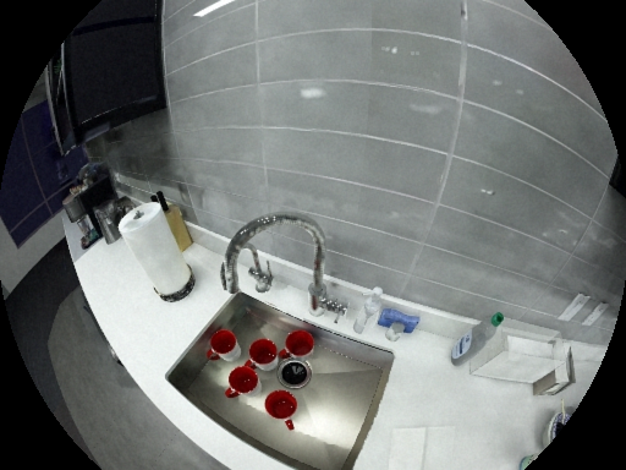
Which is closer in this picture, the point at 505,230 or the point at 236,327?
the point at 505,230

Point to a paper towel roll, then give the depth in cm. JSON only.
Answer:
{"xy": [155, 230], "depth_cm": 51.5}

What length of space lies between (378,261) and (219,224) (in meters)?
0.567

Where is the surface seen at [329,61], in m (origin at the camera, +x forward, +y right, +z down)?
(0.308, 0.030, -0.315)

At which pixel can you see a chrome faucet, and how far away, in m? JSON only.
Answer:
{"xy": [234, 244], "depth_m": 0.383}

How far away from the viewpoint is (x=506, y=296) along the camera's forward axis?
39.5cm

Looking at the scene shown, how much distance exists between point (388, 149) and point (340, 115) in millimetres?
110

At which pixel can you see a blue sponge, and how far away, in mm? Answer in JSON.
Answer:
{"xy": [384, 320], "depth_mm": 587}

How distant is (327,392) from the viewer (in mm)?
585

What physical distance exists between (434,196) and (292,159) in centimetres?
31.2

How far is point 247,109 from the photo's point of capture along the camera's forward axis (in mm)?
435

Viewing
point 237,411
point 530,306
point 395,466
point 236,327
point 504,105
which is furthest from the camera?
point 236,327

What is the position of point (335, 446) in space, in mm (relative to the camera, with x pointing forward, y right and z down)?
(432, 68, 633)

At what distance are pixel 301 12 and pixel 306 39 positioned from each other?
6.4 cm

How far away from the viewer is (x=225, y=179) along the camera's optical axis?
601 mm

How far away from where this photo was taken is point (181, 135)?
0.577 metres

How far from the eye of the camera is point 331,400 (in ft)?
1.837

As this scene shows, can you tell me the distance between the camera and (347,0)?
0.216 meters

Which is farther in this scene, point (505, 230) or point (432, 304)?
point (432, 304)

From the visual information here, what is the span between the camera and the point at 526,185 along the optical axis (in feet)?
0.852
